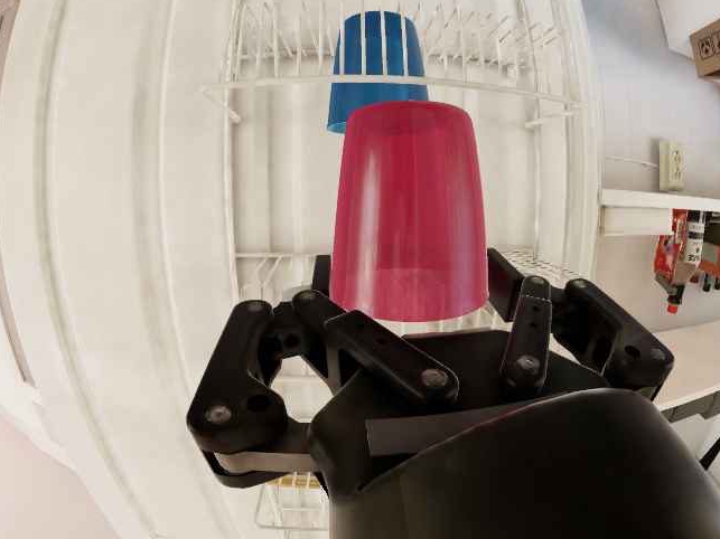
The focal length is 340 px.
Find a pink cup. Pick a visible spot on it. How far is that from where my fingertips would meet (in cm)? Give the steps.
Where the fingertips would meet: at (404, 261), depth ≈ 17.3 cm
Pink cup: at (386, 259), depth ≈ 12.5 cm
Ahead = object depth - fingertip depth = 12.5 - 17.3 = -4.8 cm
Right of the fingertips ≈ -1.4 cm
Down from the fingertips ≈ -0.3 cm
Distance = √(ahead² + right² + down²) = √((-4.8)² + (-1.4)² + (-0.3)²) = 5.0 cm
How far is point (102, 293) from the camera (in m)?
0.327
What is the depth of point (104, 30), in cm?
27.4
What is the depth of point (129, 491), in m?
0.394
